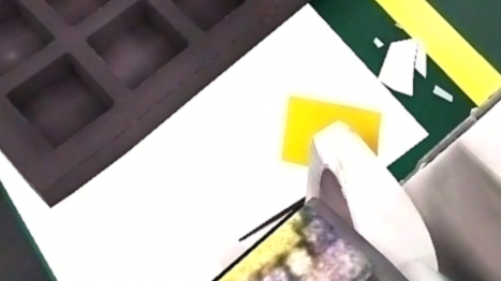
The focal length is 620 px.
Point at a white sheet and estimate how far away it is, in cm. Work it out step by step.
Pixel: (199, 173)
Edges: (28, 229), (348, 47)
Size in pixels = √((348 - 28)² + (229 - 47)²) = 368 px
Physical size ≈ 30.3 cm
Depth = focal length · physical size / size in pixels = 620 · 30.3 / 368 = 51.0 cm
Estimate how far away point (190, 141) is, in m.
0.503
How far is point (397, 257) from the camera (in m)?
0.359
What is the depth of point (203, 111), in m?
0.517
